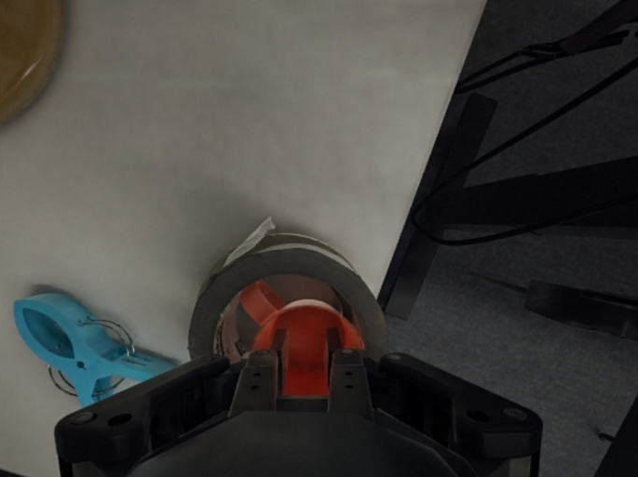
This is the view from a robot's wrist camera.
Should the hand be moved left or right to match up with the blue clip at (89, 358)? -> left
Up or down in the image to point at the blue clip at (89, 358)? -> down
